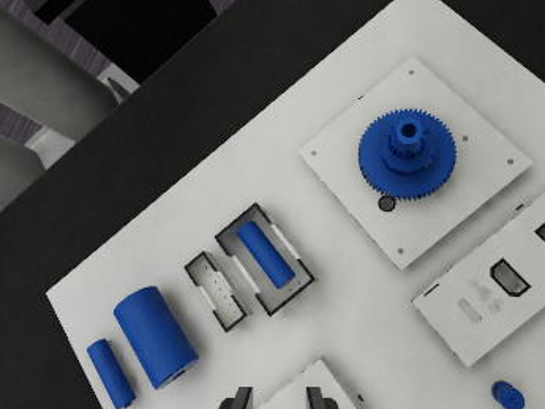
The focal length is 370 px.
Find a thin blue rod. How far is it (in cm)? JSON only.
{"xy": [119, 393], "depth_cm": 25.6}
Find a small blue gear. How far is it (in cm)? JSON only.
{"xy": [405, 130], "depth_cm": 22.3}
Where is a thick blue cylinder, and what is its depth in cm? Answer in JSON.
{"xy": [154, 318], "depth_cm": 24.7}
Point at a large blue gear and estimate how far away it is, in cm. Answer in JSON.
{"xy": [427, 179], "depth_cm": 23.7}
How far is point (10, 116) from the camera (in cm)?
136.6
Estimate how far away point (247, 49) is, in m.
0.318
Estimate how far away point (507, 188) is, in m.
0.243
